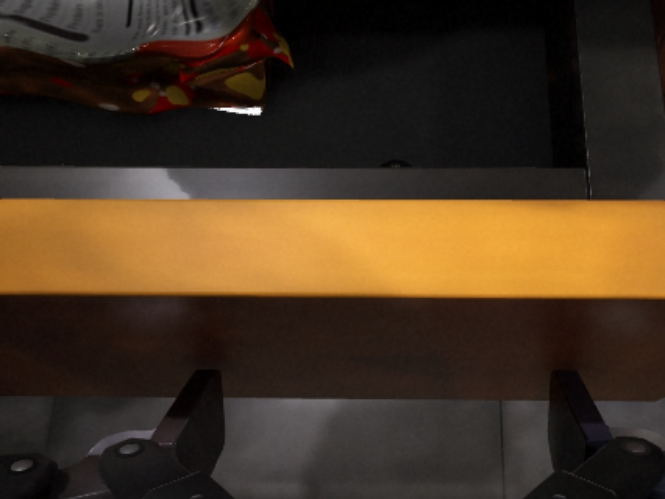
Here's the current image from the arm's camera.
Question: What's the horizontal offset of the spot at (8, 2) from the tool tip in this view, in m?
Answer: left: 0.105 m

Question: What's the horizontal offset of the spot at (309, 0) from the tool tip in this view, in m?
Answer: left: 0.026 m

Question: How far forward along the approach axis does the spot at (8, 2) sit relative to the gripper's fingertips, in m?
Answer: 0.028 m

